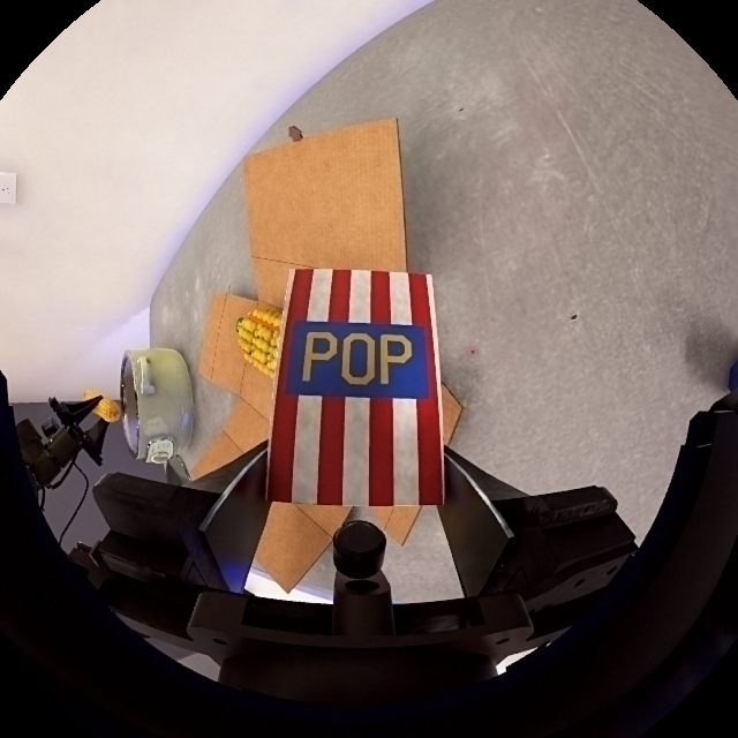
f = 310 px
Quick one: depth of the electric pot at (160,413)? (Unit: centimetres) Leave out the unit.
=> 52.3
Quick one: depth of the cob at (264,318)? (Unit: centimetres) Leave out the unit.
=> 34.9
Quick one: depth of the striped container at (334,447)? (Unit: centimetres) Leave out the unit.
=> 10.6
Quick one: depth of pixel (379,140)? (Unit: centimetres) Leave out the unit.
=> 19.9
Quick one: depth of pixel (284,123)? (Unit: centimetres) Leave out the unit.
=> 43.5
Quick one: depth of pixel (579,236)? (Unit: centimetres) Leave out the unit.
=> 19.4
